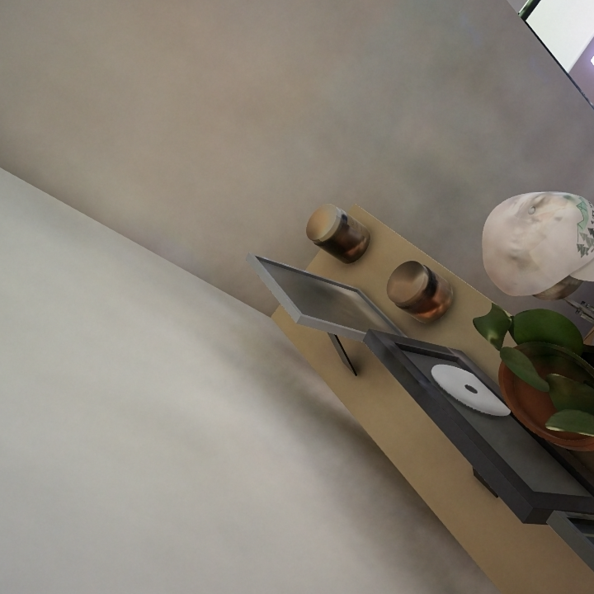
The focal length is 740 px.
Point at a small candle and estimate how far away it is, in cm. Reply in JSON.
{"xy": [407, 285], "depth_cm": 99.1}
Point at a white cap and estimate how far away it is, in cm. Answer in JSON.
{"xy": [565, 229], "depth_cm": 115.8}
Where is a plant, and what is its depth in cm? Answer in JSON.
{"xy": [556, 390], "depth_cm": 71.3}
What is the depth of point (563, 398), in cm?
71.4
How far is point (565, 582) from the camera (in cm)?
74.8
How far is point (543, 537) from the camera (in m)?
0.784
